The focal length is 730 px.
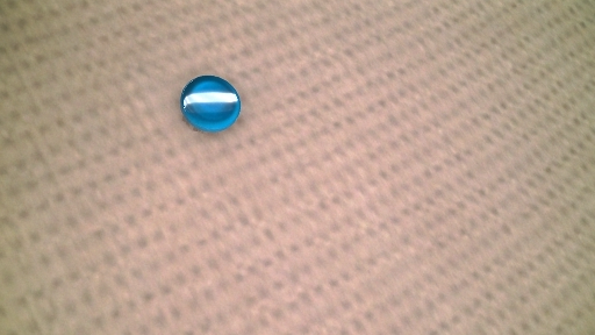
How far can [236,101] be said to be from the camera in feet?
1.203

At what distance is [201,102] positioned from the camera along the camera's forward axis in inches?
14.16

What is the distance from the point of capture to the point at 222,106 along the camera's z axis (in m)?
0.363

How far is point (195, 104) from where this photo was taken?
1.177 ft

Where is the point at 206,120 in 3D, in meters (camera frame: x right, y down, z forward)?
(-0.044, -0.023, 0.358)

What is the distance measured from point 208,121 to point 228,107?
0.51 inches

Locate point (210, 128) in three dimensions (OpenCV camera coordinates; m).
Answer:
(-0.042, -0.019, 0.358)

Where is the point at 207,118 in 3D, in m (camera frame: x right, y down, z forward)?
(-0.044, -0.024, 0.358)

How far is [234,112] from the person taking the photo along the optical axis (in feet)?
1.194

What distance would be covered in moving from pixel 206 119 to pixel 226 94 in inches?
0.69

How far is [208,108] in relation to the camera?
0.360 metres

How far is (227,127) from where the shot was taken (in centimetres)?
36.3

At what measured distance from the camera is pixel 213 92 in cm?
36.4

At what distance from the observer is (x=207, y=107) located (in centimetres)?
36.0

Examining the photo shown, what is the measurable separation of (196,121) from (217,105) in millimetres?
14
